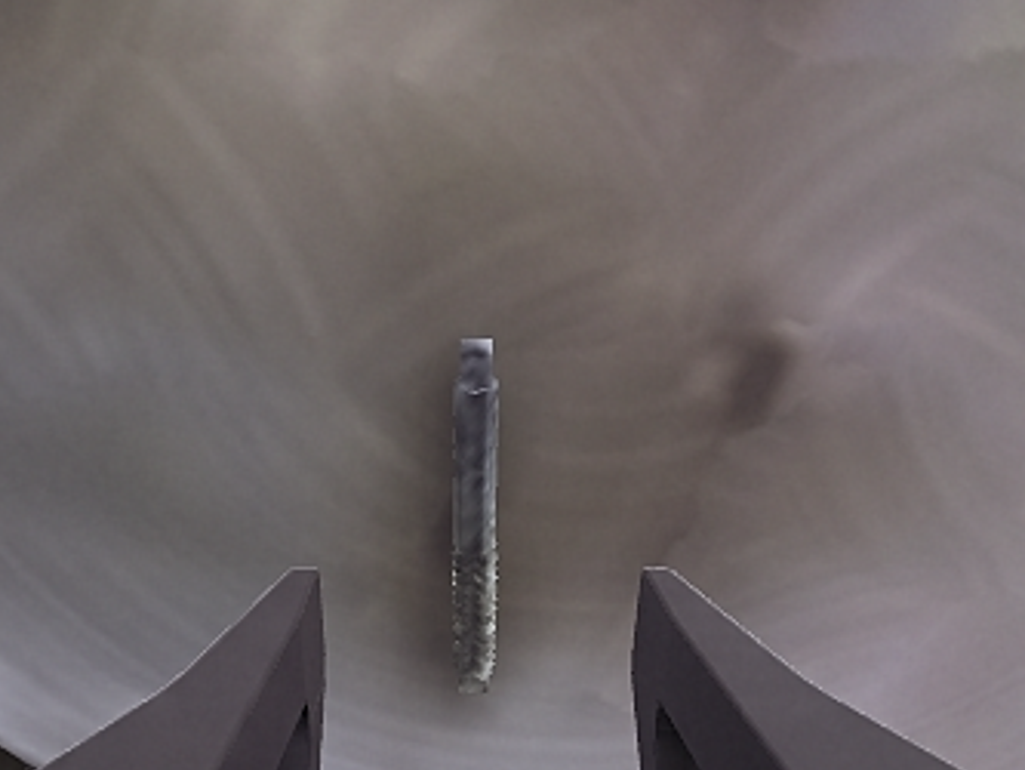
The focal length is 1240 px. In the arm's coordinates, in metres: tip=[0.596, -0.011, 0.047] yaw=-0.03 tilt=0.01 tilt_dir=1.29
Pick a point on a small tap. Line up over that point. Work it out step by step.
Small tap: pixel (469, 451)
Spot straight below the gripper: (474, 500)
Error right in the image ~ 0.000 m
Error up in the image ~ 0.007 m
Image right, in the arm's axes = (cos(yaw), sin(yaw)) = (cos(-0.03), sin(-0.03)) = (1.000, -0.030)
Image up, in the arm's axes = (-sin(yaw), cos(yaw)) = (0.030, 1.000)
Move = error right * image right + error up * image up = 0.000 * (1.000, -0.030) + 0.007 * (0.030, 1.000) = (0.000, 0.007) m
New position = tip + move = (0.596, -0.011) + (0.000, 0.007) = (0.596, -0.004) m
Length of the move = sqrt(0.000**2 + 0.007**2) = 0.007 m
Lined up before moving (within 0.02 m)? 0.007 < 0.02, so yes
